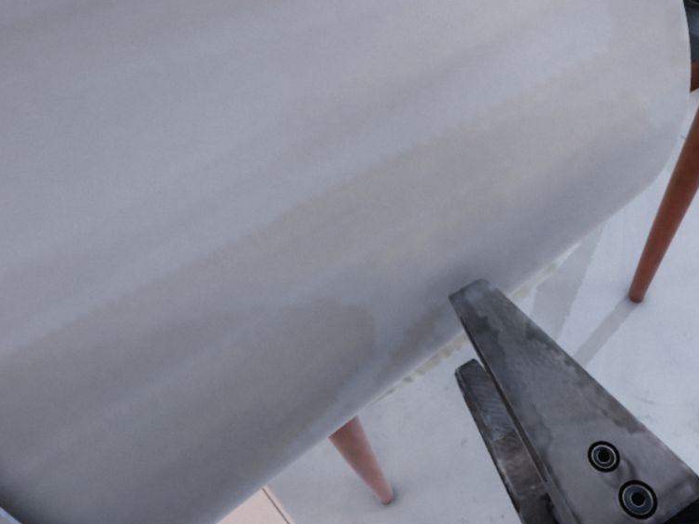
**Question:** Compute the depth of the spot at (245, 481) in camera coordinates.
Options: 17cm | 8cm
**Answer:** 17cm

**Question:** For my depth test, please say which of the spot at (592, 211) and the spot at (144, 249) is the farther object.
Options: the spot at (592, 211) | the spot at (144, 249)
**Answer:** the spot at (592, 211)

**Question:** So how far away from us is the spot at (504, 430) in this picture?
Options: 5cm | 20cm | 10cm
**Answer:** 20cm

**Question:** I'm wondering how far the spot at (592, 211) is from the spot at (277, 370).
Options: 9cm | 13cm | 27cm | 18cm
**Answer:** 13cm

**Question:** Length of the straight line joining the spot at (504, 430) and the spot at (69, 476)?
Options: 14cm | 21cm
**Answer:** 14cm

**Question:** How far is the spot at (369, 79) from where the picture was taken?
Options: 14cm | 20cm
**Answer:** 14cm

